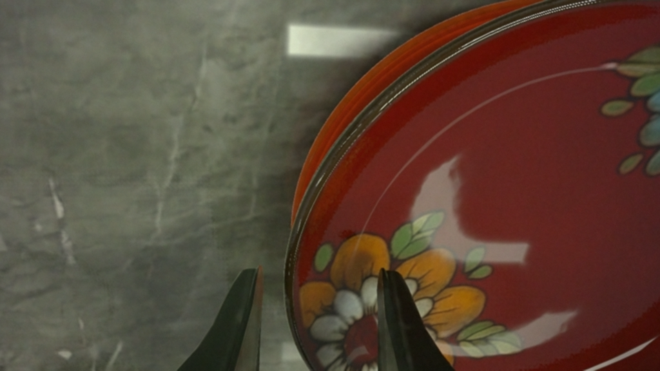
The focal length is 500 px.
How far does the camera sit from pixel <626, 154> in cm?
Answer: 14.7 centimeters.
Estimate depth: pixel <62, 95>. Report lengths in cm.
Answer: Roughly 15.7 centimeters from the viewpoint.
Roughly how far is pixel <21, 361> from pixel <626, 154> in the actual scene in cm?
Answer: Somewhere around 23.5 centimeters.
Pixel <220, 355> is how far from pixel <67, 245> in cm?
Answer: That's roughly 10.4 centimeters.
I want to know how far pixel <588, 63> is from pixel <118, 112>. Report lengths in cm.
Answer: My estimate is 13.9 centimeters.
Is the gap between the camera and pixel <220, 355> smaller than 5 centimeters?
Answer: No
